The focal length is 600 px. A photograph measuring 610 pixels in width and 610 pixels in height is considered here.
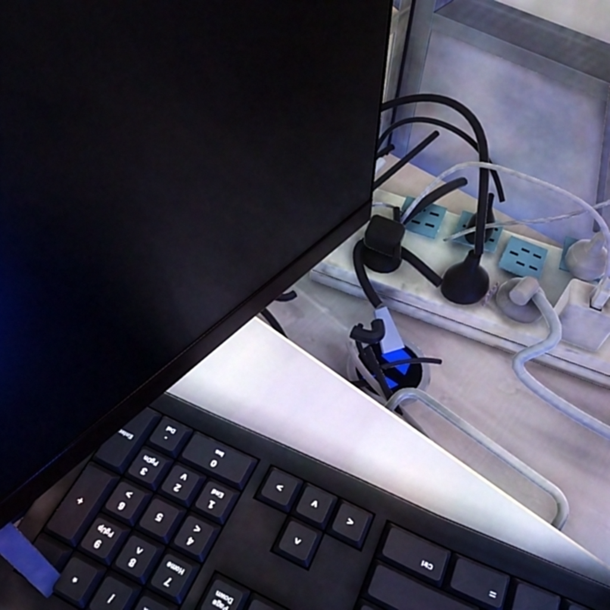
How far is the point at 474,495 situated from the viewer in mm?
329

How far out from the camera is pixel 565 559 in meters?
0.310

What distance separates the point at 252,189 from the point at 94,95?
8.6 centimetres

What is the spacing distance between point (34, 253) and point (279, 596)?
7.44 inches

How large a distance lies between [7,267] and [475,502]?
265 millimetres

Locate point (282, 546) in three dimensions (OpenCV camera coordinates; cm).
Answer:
(-1.0, 11.3, 27.9)

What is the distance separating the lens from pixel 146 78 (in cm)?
17.2

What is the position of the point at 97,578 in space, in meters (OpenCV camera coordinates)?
(-0.093, 0.123, 0.269)

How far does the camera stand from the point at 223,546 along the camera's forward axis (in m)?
0.282

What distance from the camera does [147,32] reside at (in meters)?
0.164

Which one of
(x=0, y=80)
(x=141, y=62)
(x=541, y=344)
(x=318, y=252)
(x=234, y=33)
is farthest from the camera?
(x=541, y=344)

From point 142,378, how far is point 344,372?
0.218 metres

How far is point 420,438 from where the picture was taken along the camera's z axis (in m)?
0.348

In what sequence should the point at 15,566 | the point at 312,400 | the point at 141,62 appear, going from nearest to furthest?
the point at 141,62 < the point at 15,566 < the point at 312,400

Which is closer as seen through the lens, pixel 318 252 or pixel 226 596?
pixel 226 596

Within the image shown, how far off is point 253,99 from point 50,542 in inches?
8.55

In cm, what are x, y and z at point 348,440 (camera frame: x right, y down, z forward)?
(2.5, 7.8, 34.5)

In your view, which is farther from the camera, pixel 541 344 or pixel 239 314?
pixel 541 344

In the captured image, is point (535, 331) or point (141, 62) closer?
point (141, 62)

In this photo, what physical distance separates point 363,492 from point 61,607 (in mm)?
148

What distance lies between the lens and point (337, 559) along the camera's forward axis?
0.282 meters

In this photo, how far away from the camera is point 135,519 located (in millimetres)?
286

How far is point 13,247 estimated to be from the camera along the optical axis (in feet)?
0.552
